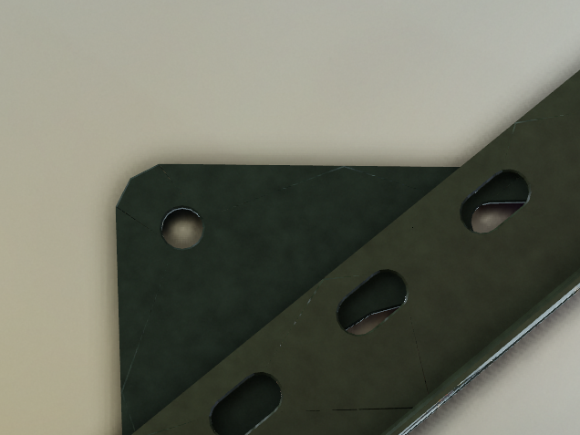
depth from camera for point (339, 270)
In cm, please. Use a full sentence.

The camera's distance to point (339, 270) comes out to 23.0 cm.

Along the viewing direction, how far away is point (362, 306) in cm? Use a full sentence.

From the viewpoint of this photo, point (362, 306) is 23.1 cm away.

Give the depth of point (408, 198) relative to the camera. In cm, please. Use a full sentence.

The z-distance from the camera to point (408, 198) is 23.5 cm.

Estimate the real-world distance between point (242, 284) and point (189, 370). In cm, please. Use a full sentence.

Measured point to point, point (242, 284) and point (189, 370) are 1.6 cm apart.

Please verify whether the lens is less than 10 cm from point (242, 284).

No

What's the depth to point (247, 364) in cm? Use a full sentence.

Point (247, 364) sits 22.7 cm from the camera.

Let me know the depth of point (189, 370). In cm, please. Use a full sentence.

The estimated depth of point (189, 370) from the camera is 22.9 cm.

